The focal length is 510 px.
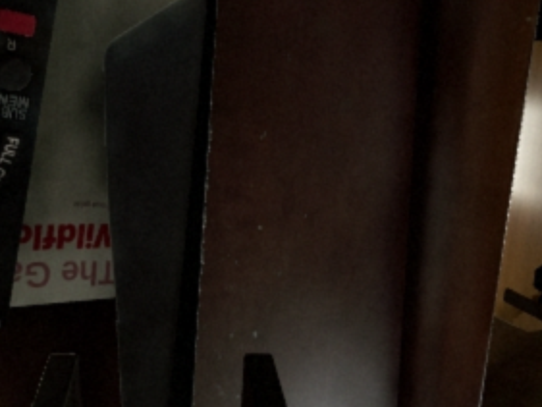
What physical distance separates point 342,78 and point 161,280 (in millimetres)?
115

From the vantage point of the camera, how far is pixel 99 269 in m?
0.153

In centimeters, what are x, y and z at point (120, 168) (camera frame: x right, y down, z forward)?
(-3.6, -0.8, 11.6)

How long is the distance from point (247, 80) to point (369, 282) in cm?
12.5

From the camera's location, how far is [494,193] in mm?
243

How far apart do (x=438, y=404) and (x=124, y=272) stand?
227mm

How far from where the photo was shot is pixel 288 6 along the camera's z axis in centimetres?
17.3

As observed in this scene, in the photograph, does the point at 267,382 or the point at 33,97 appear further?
the point at 267,382

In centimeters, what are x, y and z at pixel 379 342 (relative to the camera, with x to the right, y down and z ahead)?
(5.1, 6.9, 27.8)

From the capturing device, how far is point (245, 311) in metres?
0.212

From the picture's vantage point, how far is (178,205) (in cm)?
11.5

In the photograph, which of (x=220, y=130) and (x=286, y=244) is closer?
(x=220, y=130)

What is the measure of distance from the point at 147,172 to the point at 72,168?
35 mm

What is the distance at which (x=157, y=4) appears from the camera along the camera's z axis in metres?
0.136

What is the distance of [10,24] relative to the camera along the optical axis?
9.3 cm

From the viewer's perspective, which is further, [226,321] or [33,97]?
[226,321]

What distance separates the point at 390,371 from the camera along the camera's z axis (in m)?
0.295
